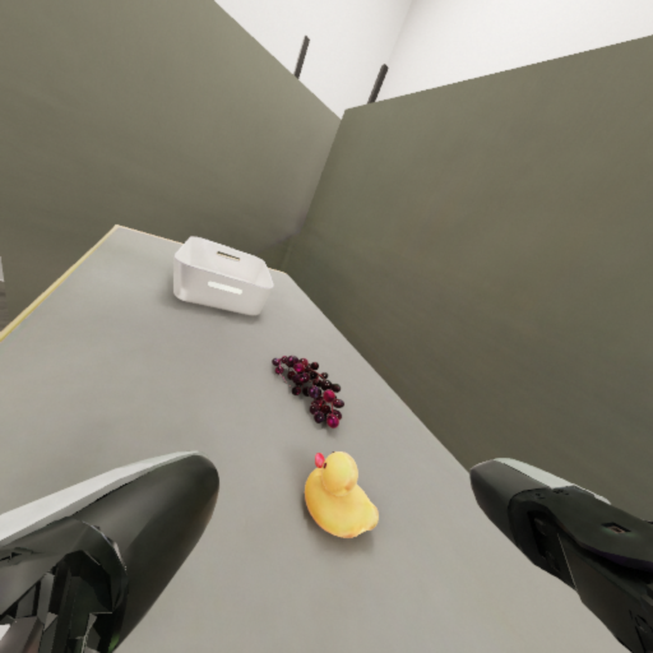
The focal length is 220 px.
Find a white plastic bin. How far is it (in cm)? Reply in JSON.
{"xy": [197, 264], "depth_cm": 69.6}
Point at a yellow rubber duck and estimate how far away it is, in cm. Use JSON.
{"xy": [341, 504], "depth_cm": 23.2}
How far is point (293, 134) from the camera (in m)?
1.142
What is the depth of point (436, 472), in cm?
37.1
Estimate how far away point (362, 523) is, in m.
0.230
